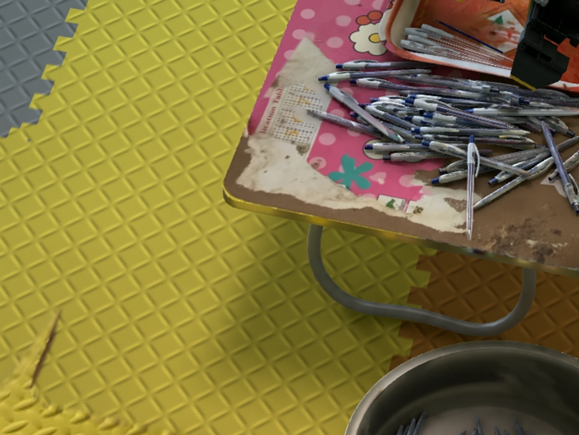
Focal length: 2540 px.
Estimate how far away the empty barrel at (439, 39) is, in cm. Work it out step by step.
True size ≈ 12.6 cm
Edges: (405, 29), (494, 56)
Size in pixels = √((494 − 405)² + (56 − 29)²) = 93 px
Depth = focal length × true size ÷ size in pixels = 2540 × 12.6 ÷ 93 = 344.1 cm
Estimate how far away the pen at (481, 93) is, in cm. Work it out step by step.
True size ≈ 14.7 cm
Edges: (417, 87), (529, 99)
Size in pixels = √((529 − 417)² + (99 − 87)²) = 113 px
Depth = focal length × true size ÷ size in pixels = 2540 × 14.7 ÷ 113 = 330.4 cm
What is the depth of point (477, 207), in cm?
316.4
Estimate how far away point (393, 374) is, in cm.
321.1
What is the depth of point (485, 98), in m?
3.254
